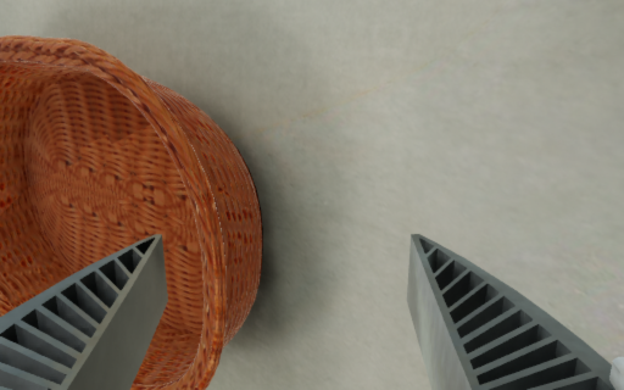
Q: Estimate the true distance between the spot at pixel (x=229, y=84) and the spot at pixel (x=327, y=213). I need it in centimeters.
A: It comes to 10.2 cm.
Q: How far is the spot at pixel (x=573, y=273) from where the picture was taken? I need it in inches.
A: Maybe 9.3 in.
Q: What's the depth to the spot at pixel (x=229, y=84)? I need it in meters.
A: 0.335 m, roughly.
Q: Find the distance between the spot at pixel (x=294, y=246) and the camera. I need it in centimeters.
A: Somewhere near 33.1 cm.
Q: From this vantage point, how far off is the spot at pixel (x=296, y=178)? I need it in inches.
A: Approximately 12.5 in.
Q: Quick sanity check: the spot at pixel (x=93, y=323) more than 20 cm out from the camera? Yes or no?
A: no
